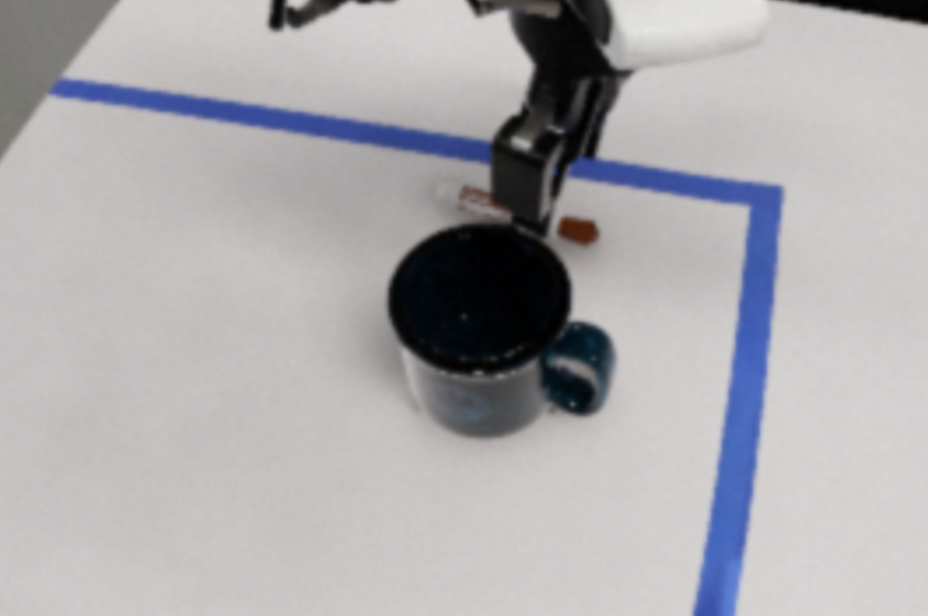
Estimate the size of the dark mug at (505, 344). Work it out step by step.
True size ≈ 12.8 cm
Edge pixels: (467, 224), (531, 426)
Size in pixels = √((531 - 467)² + (426 - 224)²) = 212 px
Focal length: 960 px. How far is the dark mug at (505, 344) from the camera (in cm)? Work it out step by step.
Distance = focal length · true size / size in pixels = 960 · 12.8 / 212 = 58.0 cm
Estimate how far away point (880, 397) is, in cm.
57.8
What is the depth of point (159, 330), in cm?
63.4
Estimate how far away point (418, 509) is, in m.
0.543
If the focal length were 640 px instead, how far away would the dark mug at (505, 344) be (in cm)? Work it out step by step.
Distance = focal length · true size / size in pixels = 640 · 12.8 / 212 = 38.6 cm
